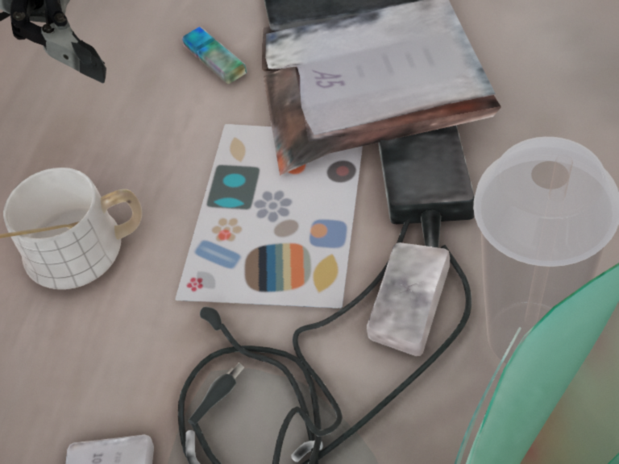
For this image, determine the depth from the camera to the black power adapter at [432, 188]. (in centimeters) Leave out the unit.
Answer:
83.7
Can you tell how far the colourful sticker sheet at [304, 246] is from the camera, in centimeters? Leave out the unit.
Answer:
84.8
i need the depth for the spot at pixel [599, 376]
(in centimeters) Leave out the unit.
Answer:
59.7
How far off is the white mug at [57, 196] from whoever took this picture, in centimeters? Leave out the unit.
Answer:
86.5
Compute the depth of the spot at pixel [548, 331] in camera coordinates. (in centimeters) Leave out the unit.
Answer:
52.6
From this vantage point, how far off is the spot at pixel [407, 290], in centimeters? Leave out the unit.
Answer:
81.0
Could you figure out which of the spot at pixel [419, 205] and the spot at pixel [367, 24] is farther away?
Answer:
spot at pixel [367, 24]
